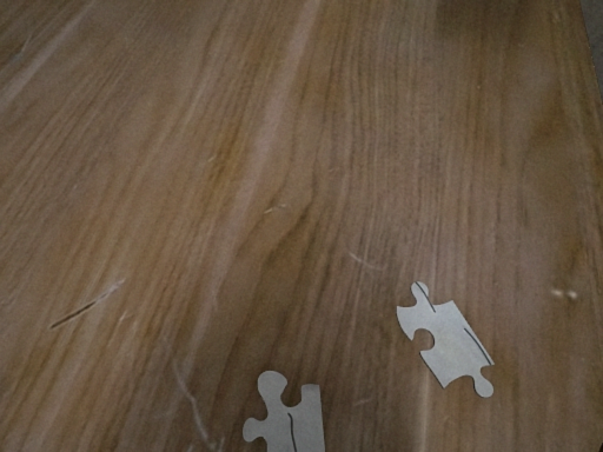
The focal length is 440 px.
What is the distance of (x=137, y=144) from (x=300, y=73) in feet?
0.405

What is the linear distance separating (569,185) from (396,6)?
0.202 m

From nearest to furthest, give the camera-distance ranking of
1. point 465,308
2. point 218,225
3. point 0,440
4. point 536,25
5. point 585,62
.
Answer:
point 0,440 < point 465,308 < point 218,225 < point 585,62 < point 536,25

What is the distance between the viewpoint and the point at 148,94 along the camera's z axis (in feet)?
0.982

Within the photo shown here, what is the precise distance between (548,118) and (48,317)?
320 millimetres

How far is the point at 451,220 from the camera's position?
0.250 meters

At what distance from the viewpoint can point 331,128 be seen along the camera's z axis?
0.287 m

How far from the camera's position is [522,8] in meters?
0.368

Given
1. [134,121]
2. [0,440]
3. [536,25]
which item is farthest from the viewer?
[536,25]

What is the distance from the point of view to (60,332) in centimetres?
20.9

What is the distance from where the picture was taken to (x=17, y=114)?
0.286 m

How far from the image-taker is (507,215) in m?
0.253

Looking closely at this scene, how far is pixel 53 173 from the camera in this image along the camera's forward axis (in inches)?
10.26

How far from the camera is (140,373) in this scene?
7.88 inches

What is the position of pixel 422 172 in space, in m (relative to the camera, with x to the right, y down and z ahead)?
(0.073, -0.032, 0.269)

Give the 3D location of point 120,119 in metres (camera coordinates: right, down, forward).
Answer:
(-0.116, -0.069, 0.286)

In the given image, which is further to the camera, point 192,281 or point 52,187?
point 52,187

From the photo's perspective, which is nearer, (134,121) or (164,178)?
(164,178)

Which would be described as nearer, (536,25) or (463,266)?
(463,266)

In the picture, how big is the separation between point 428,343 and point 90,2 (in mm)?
358

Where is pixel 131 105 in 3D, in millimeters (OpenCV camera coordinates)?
(-112, -80, 293)

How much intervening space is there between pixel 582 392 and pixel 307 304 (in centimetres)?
13.1

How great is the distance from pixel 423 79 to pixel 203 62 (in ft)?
0.517
